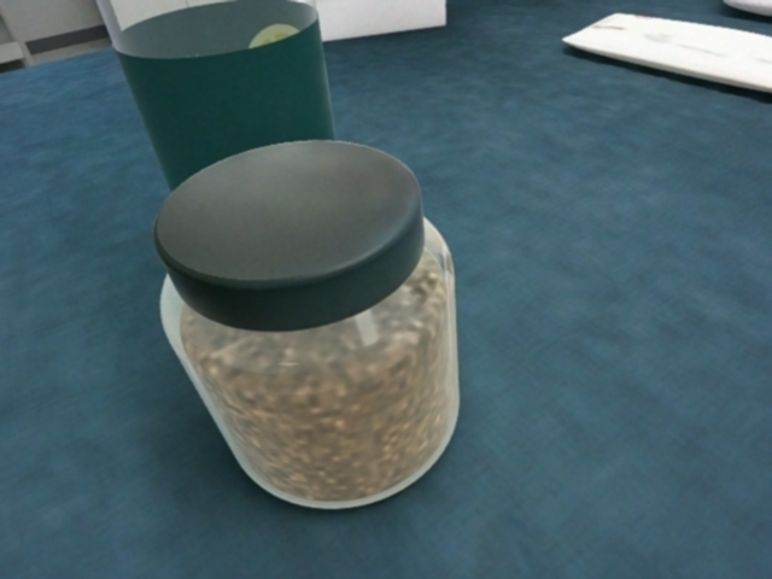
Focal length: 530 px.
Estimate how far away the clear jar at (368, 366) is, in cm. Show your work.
Physical size ≈ 6.7 cm
Opposite edges: (205, 402), (457, 347)
Size in the image = sqrt((457 - 205)^2 + (402 - 347)^2) = 258 px
Distance = focal length * physical size / size in the image = 530 * 6.7 / 258 = 13.8 cm
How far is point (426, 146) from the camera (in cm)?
33.9
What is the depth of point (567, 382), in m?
0.191
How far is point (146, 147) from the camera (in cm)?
36.8
